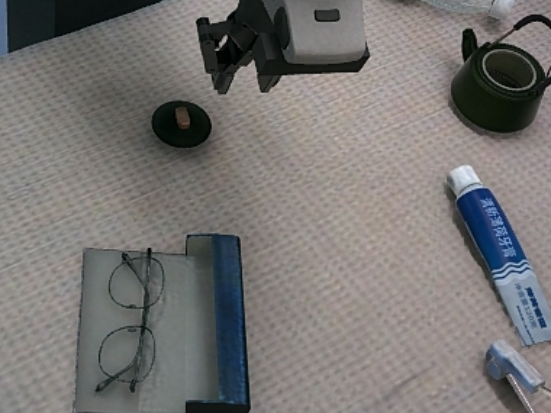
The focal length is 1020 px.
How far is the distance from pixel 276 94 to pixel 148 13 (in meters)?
0.174

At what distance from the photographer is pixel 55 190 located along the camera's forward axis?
96.6cm

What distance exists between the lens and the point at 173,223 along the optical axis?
969 millimetres

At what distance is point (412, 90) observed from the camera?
1131 millimetres

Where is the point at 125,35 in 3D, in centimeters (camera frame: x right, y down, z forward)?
(-16.3, -18.6, 109.9)

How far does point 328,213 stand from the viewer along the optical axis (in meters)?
1.011

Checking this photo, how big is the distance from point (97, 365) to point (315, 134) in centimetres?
35.0

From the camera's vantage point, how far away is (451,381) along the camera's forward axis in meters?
0.928

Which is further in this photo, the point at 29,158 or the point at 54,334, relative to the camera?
the point at 29,158

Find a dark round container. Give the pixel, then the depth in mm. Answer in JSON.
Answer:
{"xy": [485, 93], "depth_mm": 1080}

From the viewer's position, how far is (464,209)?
1.017 meters

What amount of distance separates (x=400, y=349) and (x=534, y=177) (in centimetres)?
27.3

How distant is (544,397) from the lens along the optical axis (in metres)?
0.937

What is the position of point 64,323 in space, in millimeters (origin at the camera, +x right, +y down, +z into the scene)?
(-184, 103, 887)

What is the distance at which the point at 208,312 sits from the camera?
0.917 metres

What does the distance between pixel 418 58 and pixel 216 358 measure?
457 millimetres

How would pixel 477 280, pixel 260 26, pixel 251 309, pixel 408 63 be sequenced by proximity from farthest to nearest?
pixel 408 63 → pixel 477 280 → pixel 251 309 → pixel 260 26

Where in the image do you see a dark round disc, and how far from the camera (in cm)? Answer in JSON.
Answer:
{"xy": [195, 129], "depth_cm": 101.8}

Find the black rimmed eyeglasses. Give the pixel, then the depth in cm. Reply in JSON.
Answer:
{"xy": [126, 290], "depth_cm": 90.3}

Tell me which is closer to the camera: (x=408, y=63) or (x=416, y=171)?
(x=416, y=171)
